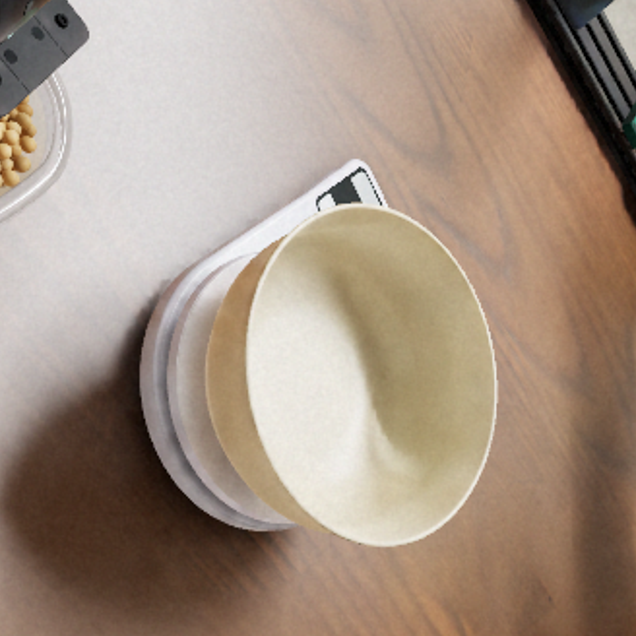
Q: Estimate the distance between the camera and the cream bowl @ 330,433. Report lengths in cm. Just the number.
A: 60.0
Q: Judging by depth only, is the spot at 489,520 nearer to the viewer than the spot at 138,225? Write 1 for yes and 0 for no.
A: 0
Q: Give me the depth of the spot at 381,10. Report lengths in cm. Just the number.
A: 73.5
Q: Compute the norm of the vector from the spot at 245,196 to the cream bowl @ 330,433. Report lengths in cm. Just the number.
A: 14.3
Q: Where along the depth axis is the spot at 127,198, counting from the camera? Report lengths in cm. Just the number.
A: 59.0
